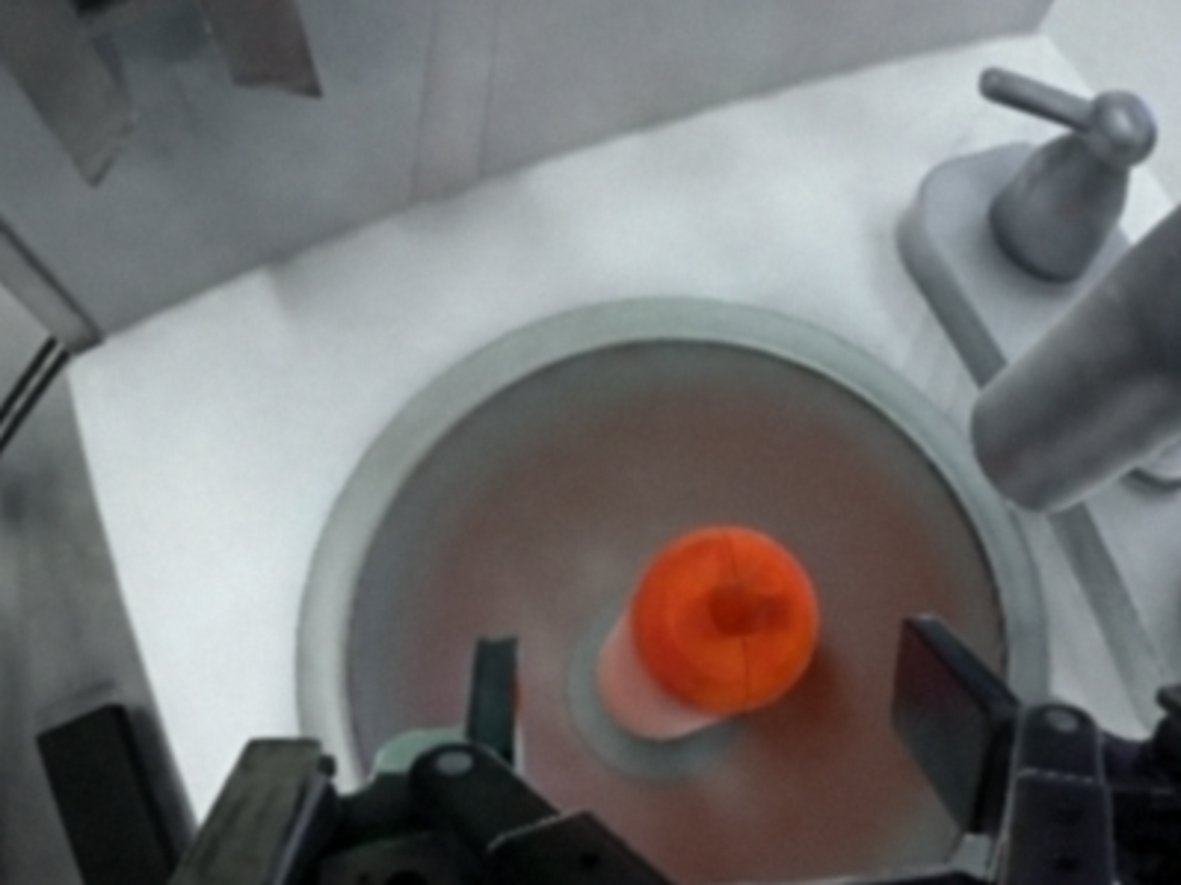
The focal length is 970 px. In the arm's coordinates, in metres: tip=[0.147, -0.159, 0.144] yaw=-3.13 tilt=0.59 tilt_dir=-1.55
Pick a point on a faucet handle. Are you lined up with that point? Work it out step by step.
Faucet handle: pixel (1046, 202)
Where the gripper would land: (653, 706)
Gap right in the picture ≈ 0.085 m
Gap up in the picture ≈ 0.095 m
Picture right, in the arm's axes = (cos(yaw), sin(yaw)) = (cos(-3.13), sin(-3.13)) = (-1.000, -0.012)
Picture up, in the arm's axes = (-sin(yaw), cos(yaw)) = (0.012, -1.000)
Move = gap right · picture right + gap up · picture up = 0.085 · (-1.000, -0.012) + 0.095 · (0.012, -1.000) = (-0.084, -0.096) m
New position = tip + move = (0.147, -0.159) + (-0.084, -0.096) = (0.063, -0.255) m
Distance to move = √((-0.084)² + (-0.096)²) = 0.128 m
Lined up (within 0.02 m)? 0.128 ≥ 0.02, so no
